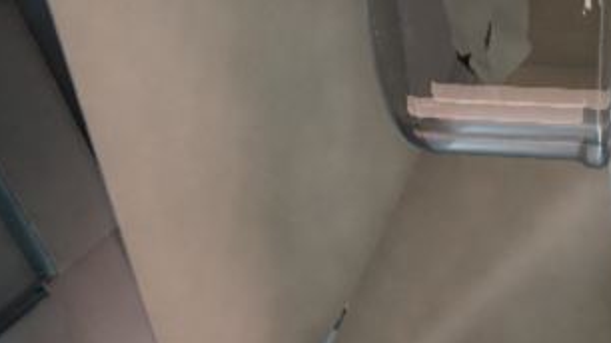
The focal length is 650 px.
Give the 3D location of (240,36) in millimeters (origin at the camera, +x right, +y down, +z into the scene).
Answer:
(-9, -20, 102)

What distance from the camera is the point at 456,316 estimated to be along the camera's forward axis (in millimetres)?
140

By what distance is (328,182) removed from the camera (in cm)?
13.6

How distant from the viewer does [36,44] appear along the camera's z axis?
394 millimetres

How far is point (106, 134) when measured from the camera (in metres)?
0.077

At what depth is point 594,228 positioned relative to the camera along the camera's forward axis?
6.44 inches

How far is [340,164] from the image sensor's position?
5.61 inches

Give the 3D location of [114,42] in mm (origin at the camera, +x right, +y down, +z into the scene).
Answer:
(-20, -14, 78)

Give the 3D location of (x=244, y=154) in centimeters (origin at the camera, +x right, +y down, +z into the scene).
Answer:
(-0.9, -0.2, 10.5)

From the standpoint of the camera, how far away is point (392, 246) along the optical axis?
0.171 m

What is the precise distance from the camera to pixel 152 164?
0.085 m

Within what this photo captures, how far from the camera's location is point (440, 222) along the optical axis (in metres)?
0.178

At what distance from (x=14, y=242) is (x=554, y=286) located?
30.4 cm
